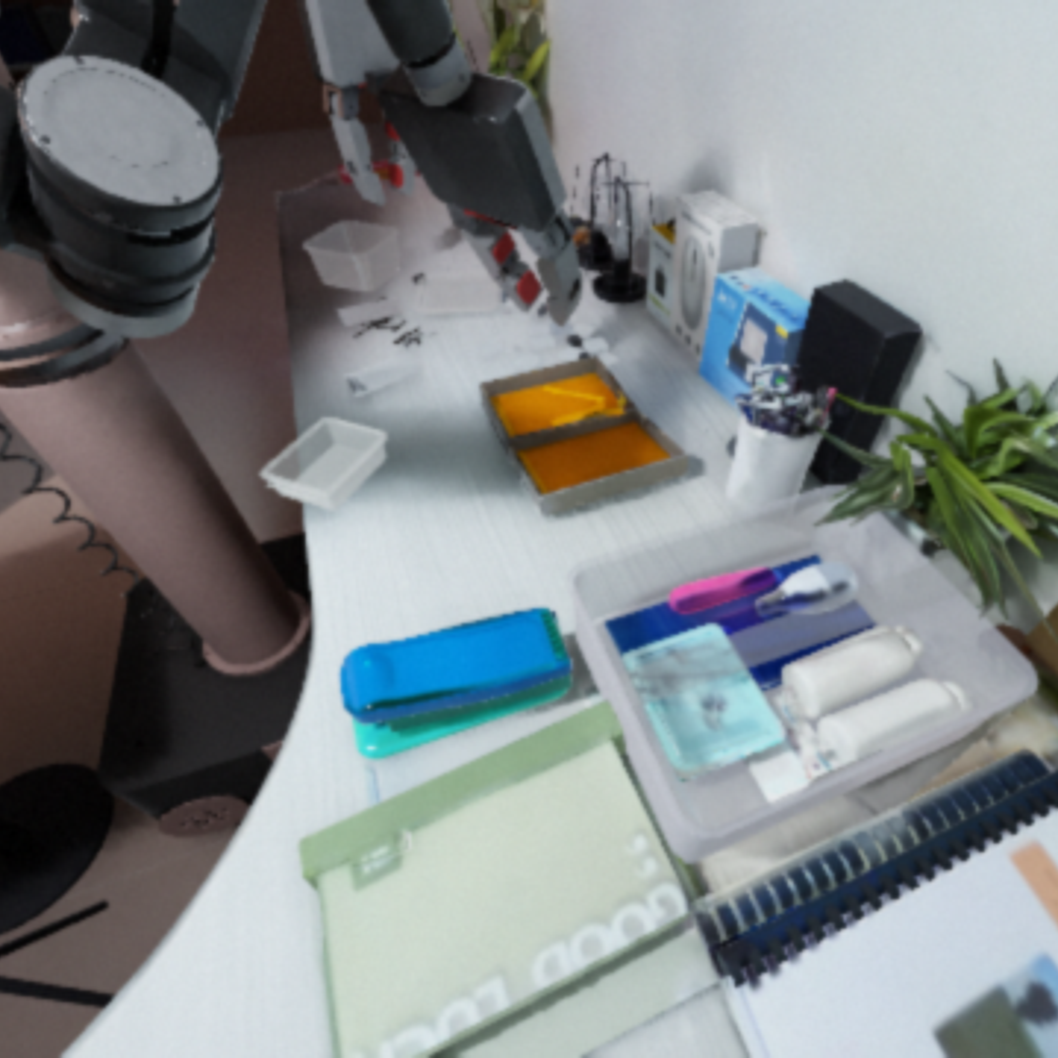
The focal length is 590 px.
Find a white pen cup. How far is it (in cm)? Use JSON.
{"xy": [765, 468], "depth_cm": 60.0}
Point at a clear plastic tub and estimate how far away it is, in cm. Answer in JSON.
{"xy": [357, 245], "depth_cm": 108.8}
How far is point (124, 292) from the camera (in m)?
0.317
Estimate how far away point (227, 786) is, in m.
1.019
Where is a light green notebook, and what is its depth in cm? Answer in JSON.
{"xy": [415, 924], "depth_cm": 36.8}
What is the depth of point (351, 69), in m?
0.792
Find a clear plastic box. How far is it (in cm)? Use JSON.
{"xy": [336, 451], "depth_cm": 73.5}
